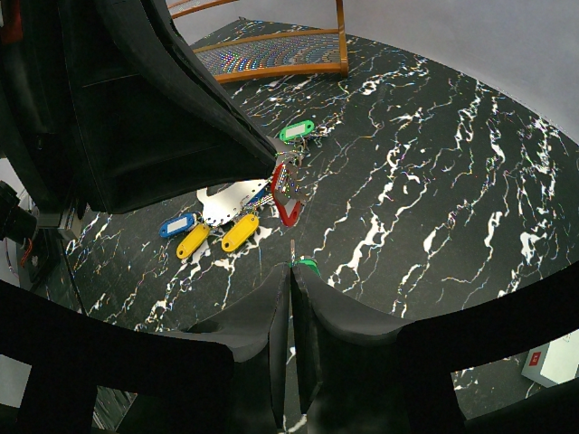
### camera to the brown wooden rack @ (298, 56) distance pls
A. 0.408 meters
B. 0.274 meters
A

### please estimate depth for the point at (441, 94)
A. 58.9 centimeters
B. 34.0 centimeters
B

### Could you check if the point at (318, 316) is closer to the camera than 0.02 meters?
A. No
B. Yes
A

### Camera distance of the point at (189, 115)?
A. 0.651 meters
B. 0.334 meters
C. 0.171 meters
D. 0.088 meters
D

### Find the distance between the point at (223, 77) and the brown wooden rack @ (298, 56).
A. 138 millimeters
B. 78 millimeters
A

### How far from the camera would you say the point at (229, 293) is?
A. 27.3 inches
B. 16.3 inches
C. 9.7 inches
C

